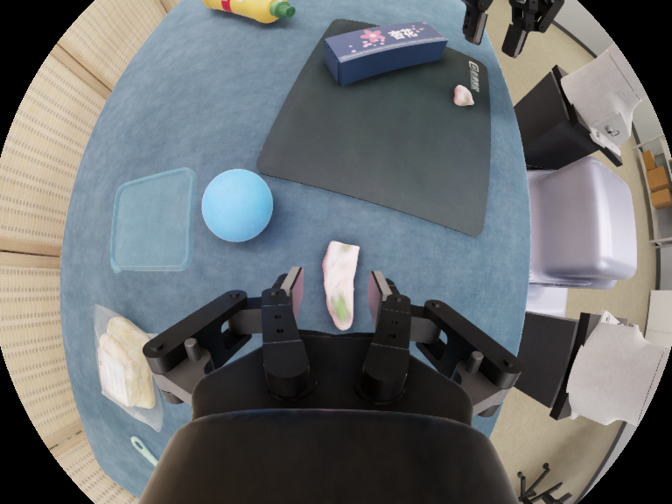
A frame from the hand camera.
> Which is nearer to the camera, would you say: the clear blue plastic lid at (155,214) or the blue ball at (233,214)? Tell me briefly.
The blue ball is closer to the camera.
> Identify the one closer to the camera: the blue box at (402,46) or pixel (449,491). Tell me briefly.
Pretty sure it's pixel (449,491).
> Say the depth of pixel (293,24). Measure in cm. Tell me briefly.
24.8 cm.
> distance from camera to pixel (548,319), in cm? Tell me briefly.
That's 28.0 cm.
